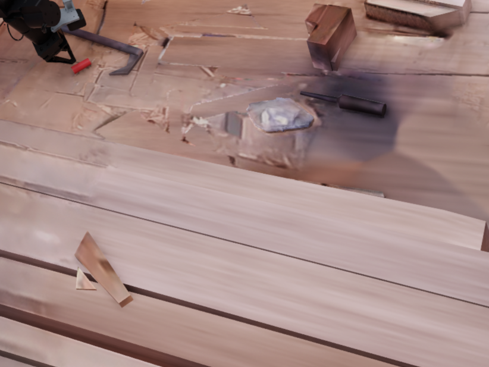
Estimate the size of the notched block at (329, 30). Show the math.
True span ≈ 14.7 cm
Edge pixels: (326, 70), (332, 5)
Span in pixels = √((332 − 326)² + (70 − 5)²) = 65 px
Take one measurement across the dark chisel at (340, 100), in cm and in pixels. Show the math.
True span ≈ 20.1 cm
Edge pixels: (299, 92), (386, 110)
Span in pixels = √((386 − 299)² + (110 − 92)²) = 89 px
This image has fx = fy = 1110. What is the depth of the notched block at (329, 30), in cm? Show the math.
Distance = focal length × true span / span in pixels = 1110 × 14.7 / 65 = 251.0 cm
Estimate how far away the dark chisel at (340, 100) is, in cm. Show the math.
Distance = focal length × true span / span in pixels = 1110 × 20.1 / 89 = 250.7 cm
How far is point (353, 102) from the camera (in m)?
2.378
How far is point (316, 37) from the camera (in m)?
2.444
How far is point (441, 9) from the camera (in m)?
2.481
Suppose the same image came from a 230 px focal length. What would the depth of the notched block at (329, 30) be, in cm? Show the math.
Distance = focal length × true span / span in pixels = 230 × 14.7 / 65 = 52.0 cm
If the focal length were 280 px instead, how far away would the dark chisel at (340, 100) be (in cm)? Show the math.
Distance = focal length × true span / span in pixels = 280 × 20.1 / 89 = 63.2 cm
